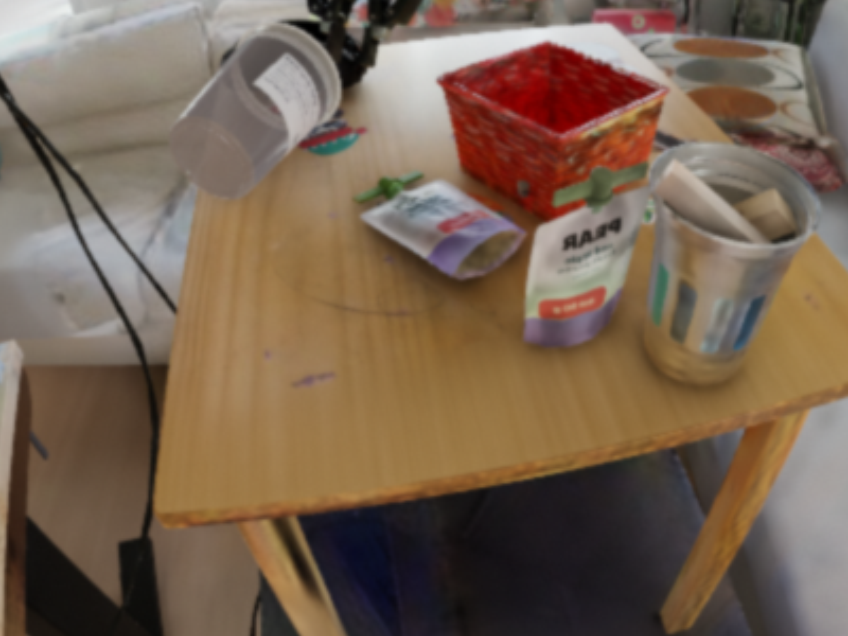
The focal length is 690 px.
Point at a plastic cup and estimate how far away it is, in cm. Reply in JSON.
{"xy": [244, 147], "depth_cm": 53.2}
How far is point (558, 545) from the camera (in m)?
0.856
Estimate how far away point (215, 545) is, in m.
1.327
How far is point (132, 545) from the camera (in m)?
1.239
